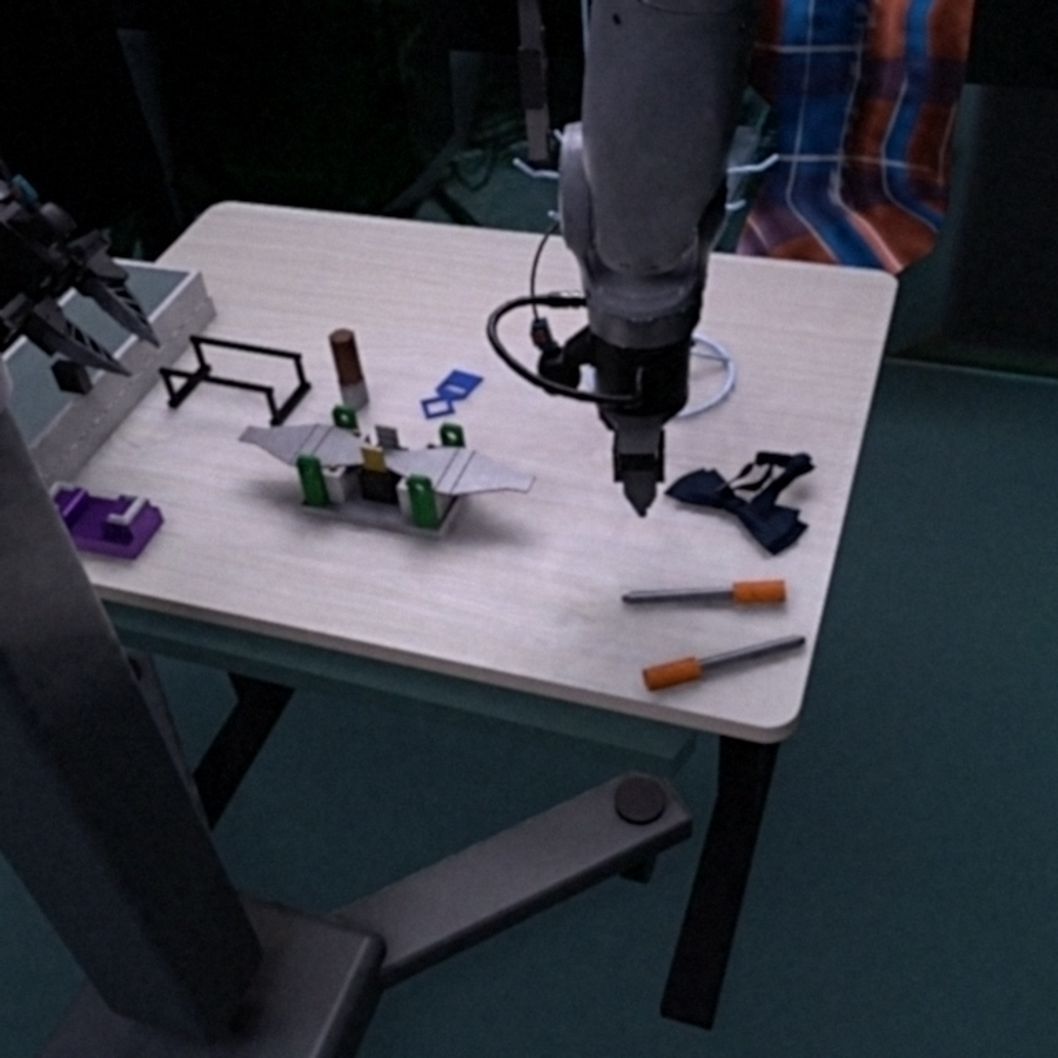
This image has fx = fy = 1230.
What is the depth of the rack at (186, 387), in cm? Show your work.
True span ≈ 14.1 cm
Edge pixels: (158, 368), (308, 393)
Span in the image = √((308 - 158)² + (393 - 368)²) = 152 px
Distance from the camera = focal length × true span / span in the image = 1230 × 14.1 / 152 = 114.1 cm
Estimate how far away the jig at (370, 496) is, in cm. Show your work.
True span ≈ 13.4 cm
Edge pixels: (300, 483), (455, 513)
Span in the image = √((455 - 300)² + (513 - 483)²) = 158 px
Distance from the camera = focal length × true span / span in the image = 1230 × 13.4 / 158 = 104.3 cm
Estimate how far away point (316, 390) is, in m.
1.199
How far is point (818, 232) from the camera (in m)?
1.773
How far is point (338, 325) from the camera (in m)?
1.277
